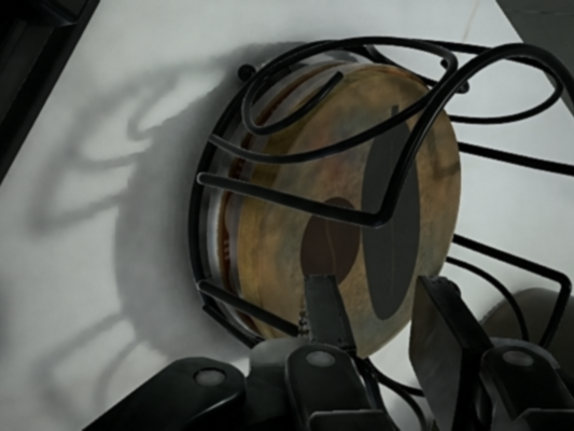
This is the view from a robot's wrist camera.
**Tell me the distance from the camera to the wire coaster basket at [517, 53].
a: 37 centimeters b: 19 centimeters**
b

**Estimate how far from the lens the surface at [517, 334] is.
a: 74 centimeters b: 37 centimeters c: 52 centimeters d: 26 centimeters**
b

**Tell me how far into the scene the surface at [438, 67] sits, measured from the camera.
a: 45 centimeters b: 94 centimeters c: 65 centimeters d: 31 centimeters**
d

**Who's farther from the camera here, the surface at [528, 82] or the surface at [310, 430]?
a: the surface at [310, 430] b: the surface at [528, 82]**
b

**So how far away from us is the surface at [86, 206] in this picture?
a: 21 centimeters b: 38 centimeters c: 12 centimeters d: 67 centimeters**
a

**Report the depth value at the surface at [87, 238].
a: 35 centimeters b: 21 centimeters**
b

